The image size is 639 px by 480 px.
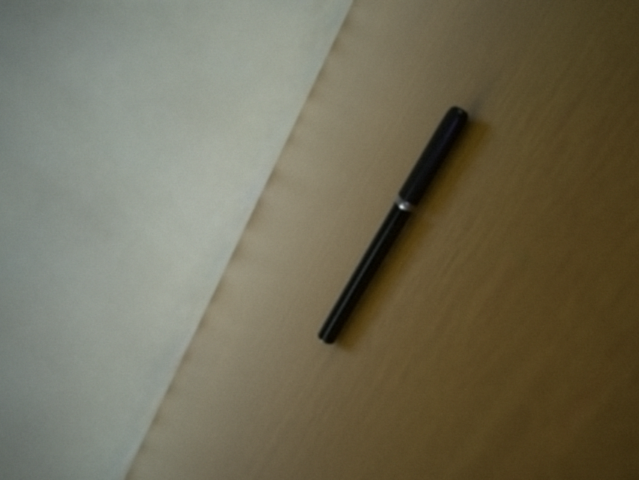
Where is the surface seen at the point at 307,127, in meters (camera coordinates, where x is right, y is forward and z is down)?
(-0.015, 0.693, -0.141)

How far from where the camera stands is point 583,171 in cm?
16.1

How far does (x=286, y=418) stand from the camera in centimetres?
32.4

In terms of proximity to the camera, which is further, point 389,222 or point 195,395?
point 195,395

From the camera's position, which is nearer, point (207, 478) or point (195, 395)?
point (207, 478)

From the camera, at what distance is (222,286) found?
85.0cm

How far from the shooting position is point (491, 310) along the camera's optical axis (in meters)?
0.177

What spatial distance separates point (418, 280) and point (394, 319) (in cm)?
2.1

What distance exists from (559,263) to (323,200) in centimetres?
30.9

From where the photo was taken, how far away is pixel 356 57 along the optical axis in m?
0.570

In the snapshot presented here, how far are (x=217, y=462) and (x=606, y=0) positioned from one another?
0.403 m

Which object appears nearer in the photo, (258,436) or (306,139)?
(258,436)

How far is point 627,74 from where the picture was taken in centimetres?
15.9

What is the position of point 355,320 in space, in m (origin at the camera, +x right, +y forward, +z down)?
(0.019, 0.284, 0.042)

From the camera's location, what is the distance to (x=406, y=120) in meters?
0.336

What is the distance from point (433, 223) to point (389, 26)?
0.993ft

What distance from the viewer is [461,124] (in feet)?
0.803
